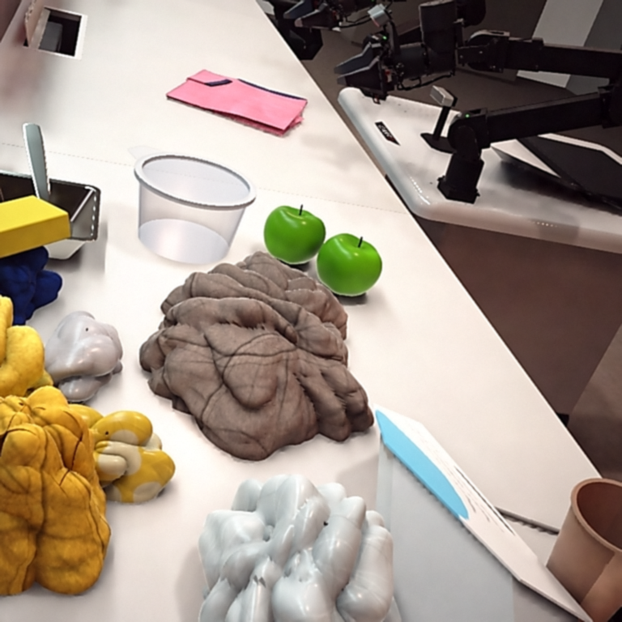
Give me the depth of the green apple at column 296, row 240. Give it in metres. Just the number.
0.926
Would you say the spot at pixel column 381, row 315 sits under 2 m away from the camera? Answer yes or no.
yes
Estimate the distance that separates the grey cloth at column 255, row 311 and the green apple at column 296, row 240. Give it in metres. Just the number.
0.255
How far is the grey cloth at column 255, row 311 from me, looking through this camera (metres)? Just the number.
0.690
